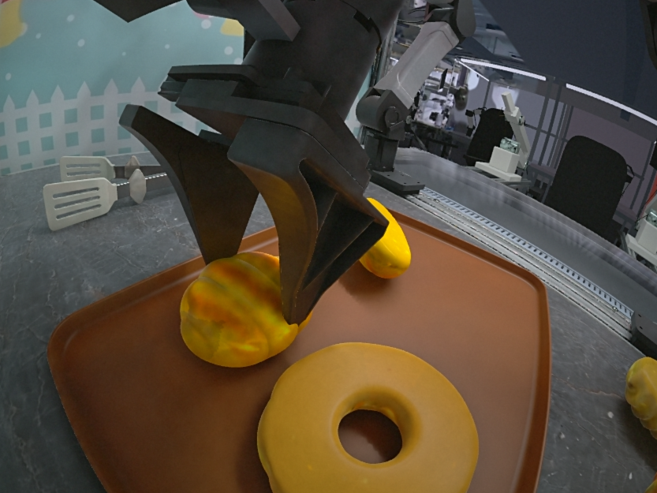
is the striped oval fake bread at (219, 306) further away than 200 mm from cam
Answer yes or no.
No.
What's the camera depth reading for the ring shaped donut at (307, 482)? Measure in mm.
86 mm.
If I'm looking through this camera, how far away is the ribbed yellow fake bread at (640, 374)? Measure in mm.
128 mm.
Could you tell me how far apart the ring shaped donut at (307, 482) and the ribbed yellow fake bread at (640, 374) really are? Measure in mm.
256 mm.
